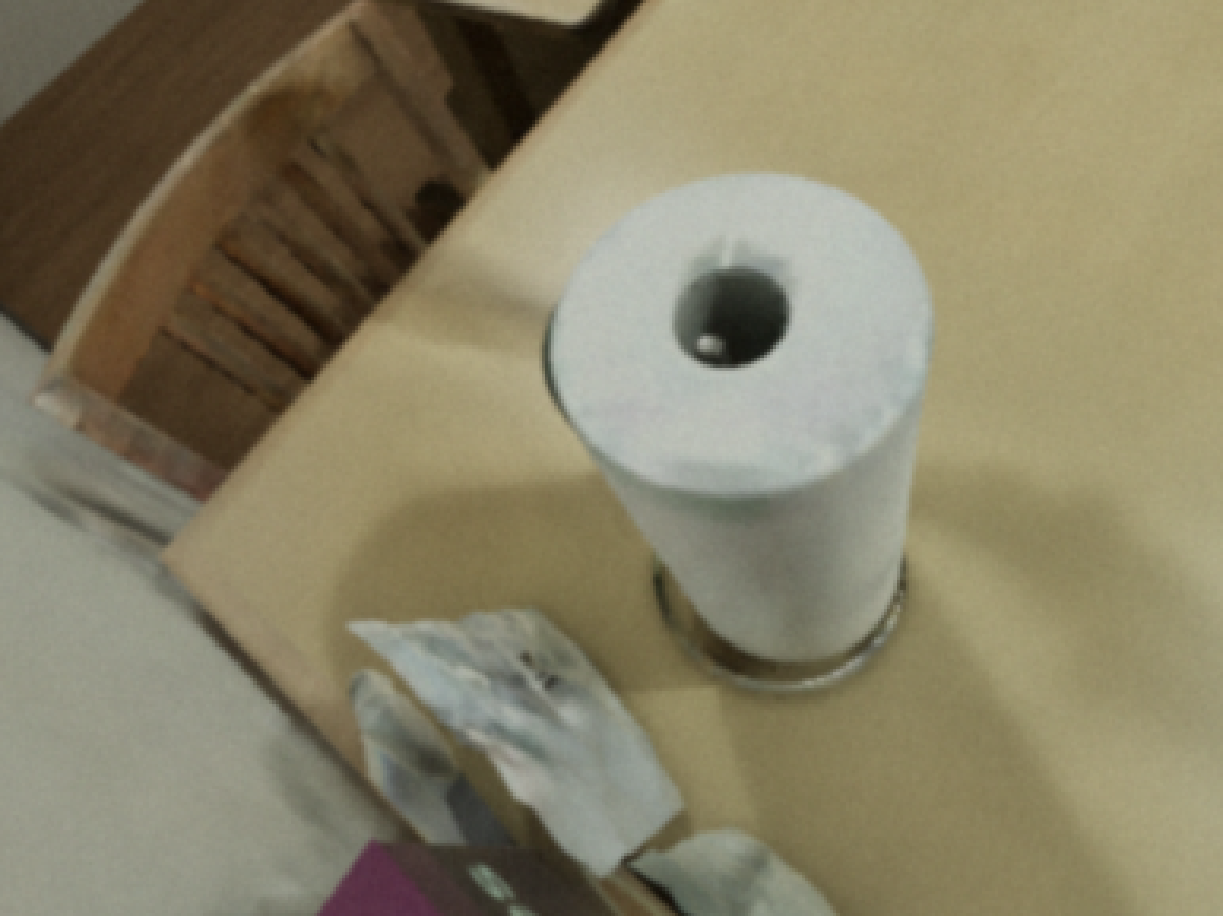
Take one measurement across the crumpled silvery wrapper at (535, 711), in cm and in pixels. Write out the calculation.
Real span ≈ 14.8 cm
Endpoints: (447, 621), (653, 833)
Span in the image = √((653 − 447)² + (833 − 621)²) = 296 px
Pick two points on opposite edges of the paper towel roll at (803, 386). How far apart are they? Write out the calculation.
Real span ≈ 12.8 cm
Endpoints: (624, 506), (931, 302)
Span in the image = √((931 − 624)² + (506 − 302)²) = 369 px
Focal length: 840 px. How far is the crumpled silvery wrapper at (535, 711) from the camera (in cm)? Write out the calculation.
Depth = focal length × real span ÷ span in the image = 840 × 14.8 ÷ 296 = 42.0 cm
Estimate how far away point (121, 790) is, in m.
0.363
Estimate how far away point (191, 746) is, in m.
0.454
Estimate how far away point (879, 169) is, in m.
0.667
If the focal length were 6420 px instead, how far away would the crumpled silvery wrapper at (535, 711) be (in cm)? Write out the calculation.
Depth = focal length × real span ÷ span in the image = 6420 × 14.8 ÷ 296 = 321.0 cm
